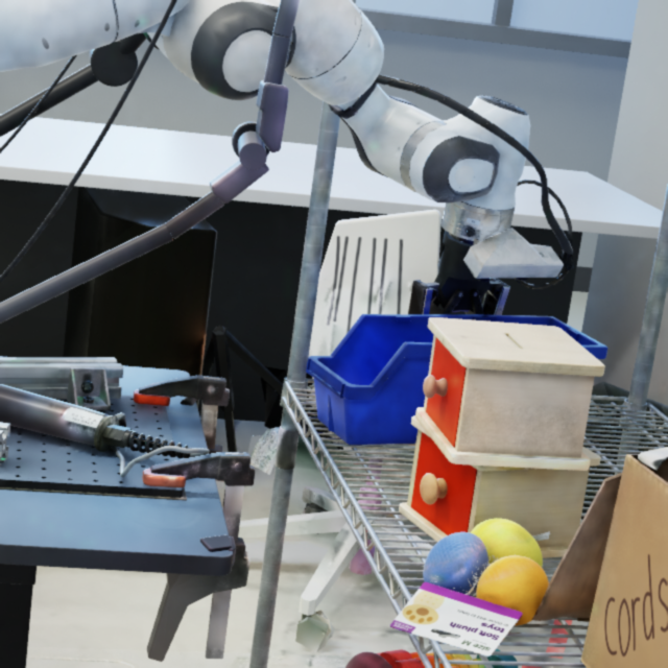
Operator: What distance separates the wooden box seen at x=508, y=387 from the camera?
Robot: I'd estimate 1.64 meters.
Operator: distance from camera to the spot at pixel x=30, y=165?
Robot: The spot at pixel x=30, y=165 sits about 3.44 meters away.
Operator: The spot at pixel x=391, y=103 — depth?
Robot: About 2.09 meters from the camera.
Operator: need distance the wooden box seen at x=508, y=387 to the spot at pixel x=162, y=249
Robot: That's roughly 1.99 meters.
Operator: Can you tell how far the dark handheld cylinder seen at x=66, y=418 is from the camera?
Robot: It's 1.72 meters away.
